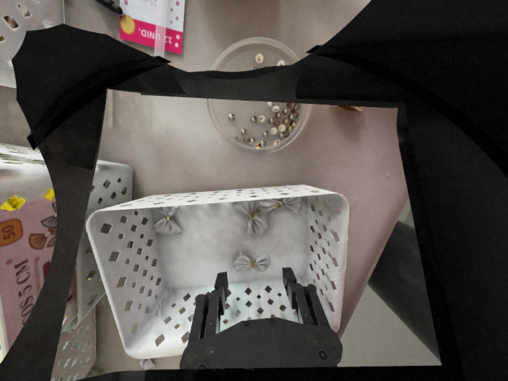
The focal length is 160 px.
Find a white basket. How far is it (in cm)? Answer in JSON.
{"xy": [212, 211], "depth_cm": 17.7}
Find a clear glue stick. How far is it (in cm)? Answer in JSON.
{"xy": [161, 16], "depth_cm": 13.1}
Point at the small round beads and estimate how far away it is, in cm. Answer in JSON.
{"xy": [294, 110], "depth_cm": 15.6}
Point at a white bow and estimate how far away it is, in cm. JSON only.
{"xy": [167, 222], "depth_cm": 17.1}
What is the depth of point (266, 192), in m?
0.136
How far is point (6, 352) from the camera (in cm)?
8.5
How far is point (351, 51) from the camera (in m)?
0.013
